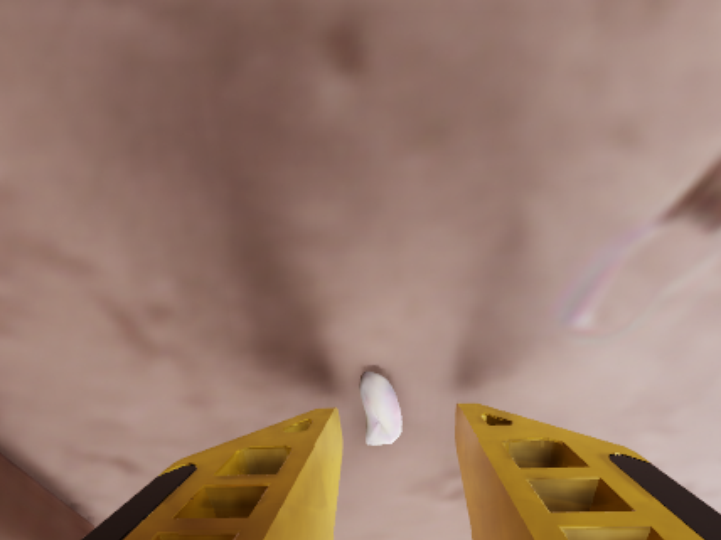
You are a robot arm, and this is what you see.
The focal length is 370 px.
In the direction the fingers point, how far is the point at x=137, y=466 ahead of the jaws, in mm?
10 millimetres
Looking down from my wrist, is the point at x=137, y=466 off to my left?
yes
